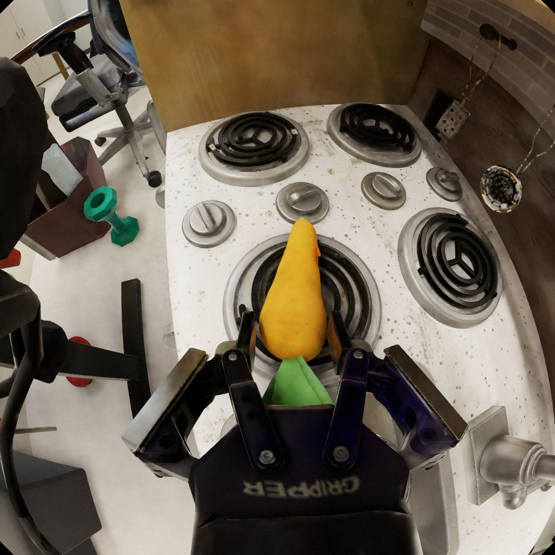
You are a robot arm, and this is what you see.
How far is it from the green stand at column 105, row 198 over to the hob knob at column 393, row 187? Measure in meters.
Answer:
0.850 meters
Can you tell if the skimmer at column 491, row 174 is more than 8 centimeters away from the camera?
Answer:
Yes
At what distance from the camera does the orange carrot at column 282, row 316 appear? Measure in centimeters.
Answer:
15.9 centimeters
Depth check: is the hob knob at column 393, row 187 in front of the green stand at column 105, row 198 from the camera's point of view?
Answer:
Yes
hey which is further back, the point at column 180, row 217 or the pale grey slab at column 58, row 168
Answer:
The pale grey slab at column 58, row 168
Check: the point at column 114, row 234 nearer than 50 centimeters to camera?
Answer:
No
